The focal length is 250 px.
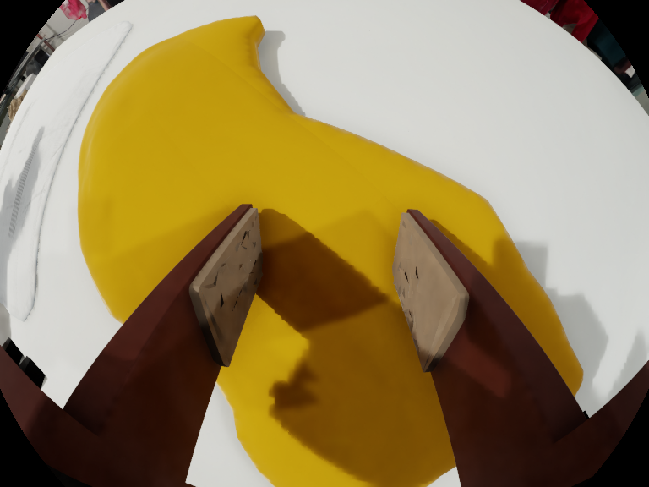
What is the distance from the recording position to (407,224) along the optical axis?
0.207 ft

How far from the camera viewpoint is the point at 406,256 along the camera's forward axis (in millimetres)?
63

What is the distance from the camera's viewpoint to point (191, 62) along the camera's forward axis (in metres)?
0.087

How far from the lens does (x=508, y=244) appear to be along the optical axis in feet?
0.280

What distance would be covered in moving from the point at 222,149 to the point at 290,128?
0.088ft

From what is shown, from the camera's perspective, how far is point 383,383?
0.069 meters

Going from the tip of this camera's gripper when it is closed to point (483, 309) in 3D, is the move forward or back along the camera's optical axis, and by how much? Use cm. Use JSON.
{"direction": "back", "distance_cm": 4.4}

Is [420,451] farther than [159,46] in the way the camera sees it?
No

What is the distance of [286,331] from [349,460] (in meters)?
0.056

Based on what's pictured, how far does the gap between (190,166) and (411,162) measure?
86 mm

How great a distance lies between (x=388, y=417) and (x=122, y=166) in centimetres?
13.7

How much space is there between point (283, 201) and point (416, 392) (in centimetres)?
7.8

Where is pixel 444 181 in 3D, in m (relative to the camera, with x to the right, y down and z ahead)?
(0.050, -0.026, 0.090)

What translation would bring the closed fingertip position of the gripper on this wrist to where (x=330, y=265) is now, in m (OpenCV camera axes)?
(0.001, 0.007, 0.000)

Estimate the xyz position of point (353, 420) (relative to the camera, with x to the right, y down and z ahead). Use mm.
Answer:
(10, 60, 67)

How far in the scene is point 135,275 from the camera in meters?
0.074

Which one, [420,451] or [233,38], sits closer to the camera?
[420,451]

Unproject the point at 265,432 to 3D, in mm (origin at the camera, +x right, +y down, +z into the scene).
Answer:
(-22, 71, 71)

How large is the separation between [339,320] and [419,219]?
0.124 ft

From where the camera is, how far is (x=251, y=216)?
0.063m

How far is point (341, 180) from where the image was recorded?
8.1 cm

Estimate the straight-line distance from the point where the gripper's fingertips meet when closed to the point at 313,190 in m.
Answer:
0.018

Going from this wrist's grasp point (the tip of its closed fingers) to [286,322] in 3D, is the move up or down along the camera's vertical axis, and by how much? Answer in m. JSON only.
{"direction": "down", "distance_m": 0.025}

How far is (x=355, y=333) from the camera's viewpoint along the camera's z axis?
72mm

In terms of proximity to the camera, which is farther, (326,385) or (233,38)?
(233,38)
